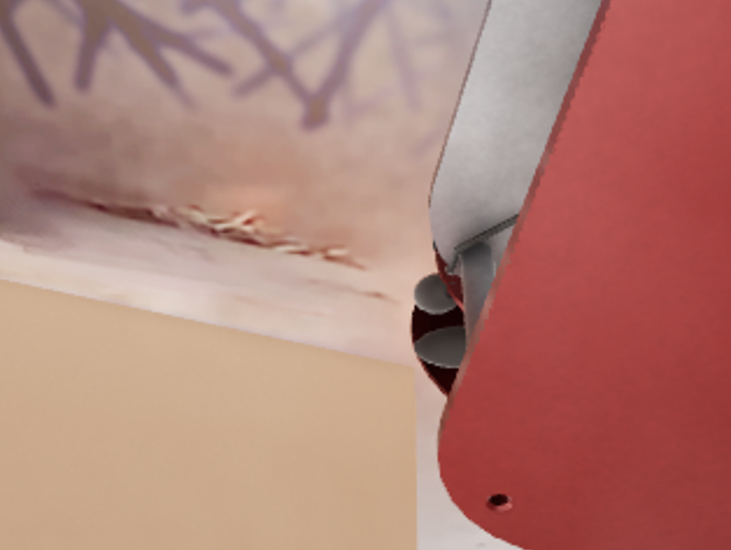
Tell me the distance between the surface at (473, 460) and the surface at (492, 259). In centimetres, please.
17.2cm
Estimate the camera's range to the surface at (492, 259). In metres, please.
Somewhere near 0.627m.
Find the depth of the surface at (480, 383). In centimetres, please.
Roughly 45.1cm.
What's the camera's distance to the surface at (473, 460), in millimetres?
About 484mm.
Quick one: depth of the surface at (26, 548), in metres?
It's 0.703m away.
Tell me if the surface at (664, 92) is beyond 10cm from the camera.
yes
